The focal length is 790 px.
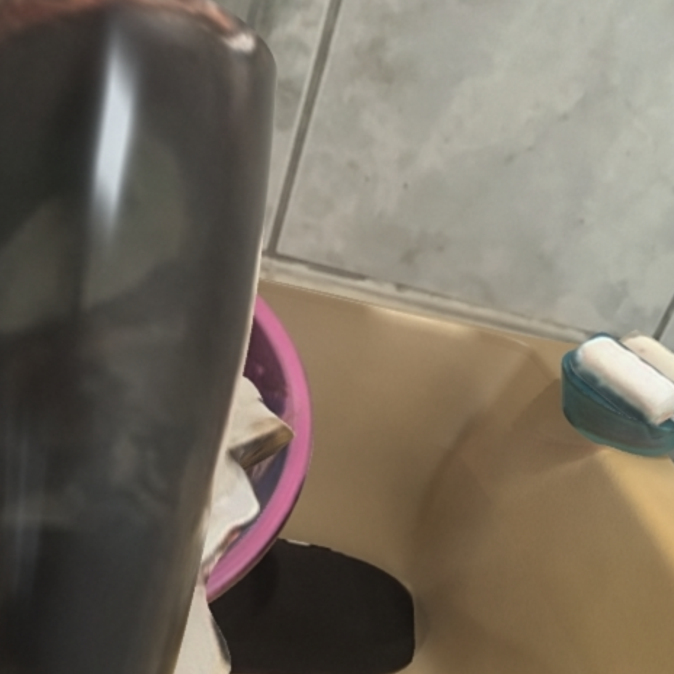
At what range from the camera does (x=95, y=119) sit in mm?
177

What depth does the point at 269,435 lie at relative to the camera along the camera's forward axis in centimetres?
36.1

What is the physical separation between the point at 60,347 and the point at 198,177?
53 millimetres

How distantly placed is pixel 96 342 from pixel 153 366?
0.01 meters

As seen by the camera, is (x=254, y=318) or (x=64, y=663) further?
(x=254, y=318)

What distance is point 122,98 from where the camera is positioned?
18.1 centimetres

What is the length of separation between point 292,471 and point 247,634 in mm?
226

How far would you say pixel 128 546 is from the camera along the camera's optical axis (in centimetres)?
16.0

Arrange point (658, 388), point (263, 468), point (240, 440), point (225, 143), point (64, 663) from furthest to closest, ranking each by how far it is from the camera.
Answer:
point (658, 388) > point (263, 468) > point (240, 440) > point (225, 143) > point (64, 663)

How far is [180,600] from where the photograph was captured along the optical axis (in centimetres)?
17.2

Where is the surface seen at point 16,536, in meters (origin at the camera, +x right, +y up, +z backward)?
(-0.062, -0.039, -0.151)

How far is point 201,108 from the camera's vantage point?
19.3 cm

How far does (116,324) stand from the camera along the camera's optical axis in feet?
0.55

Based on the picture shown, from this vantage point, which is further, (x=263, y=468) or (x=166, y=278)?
(x=263, y=468)

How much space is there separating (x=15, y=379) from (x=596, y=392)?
422 millimetres

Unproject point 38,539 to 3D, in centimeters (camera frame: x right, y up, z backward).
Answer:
(-5.8, -3.9, -15.2)

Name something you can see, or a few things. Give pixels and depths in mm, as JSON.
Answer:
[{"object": "white soap bar", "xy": [638, 384], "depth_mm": 477}, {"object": "dark vacuum dust cup", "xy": [115, 137], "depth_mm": 177}]

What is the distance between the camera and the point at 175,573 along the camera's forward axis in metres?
0.17
